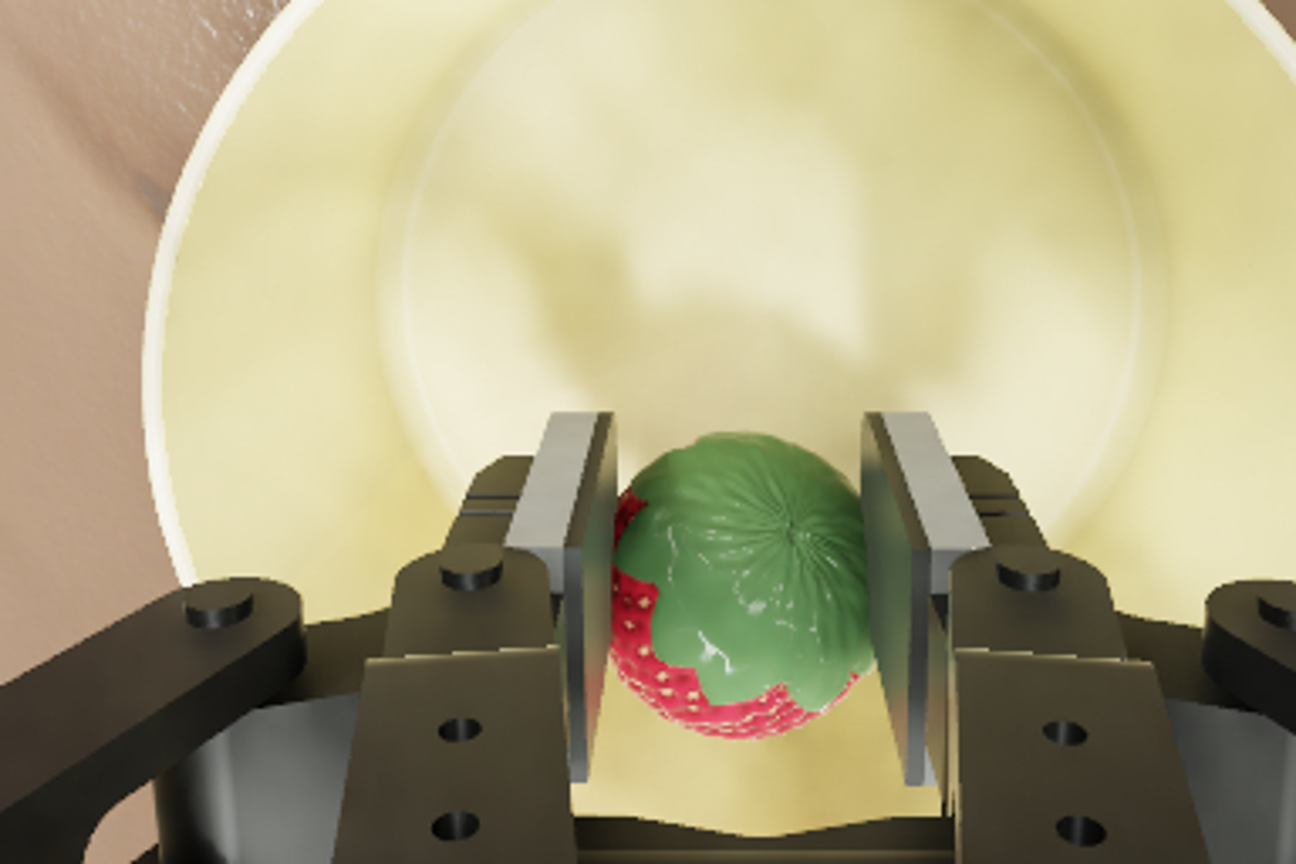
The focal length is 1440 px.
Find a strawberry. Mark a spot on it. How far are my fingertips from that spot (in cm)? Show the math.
Where the fingertips would meet: at (740, 521), depth ≈ 15.1 cm
Strawberry: at (690, 561), depth ≈ 14.4 cm
Ahead = object depth - fingertip depth = 14.4 - 15.1 = -0.7 cm
Right of the fingertips ≈ -0.5 cm
Down from the fingertips ≈ 0.3 cm
Straight-line distance = sqrt(ahead^2 + right^2 + down^2) = sqrt((-0.7)^2 + (-0.5)^2 + 0.3^2) = 0.9 cm
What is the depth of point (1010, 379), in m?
0.18
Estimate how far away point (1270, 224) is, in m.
0.14
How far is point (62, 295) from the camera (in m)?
0.19
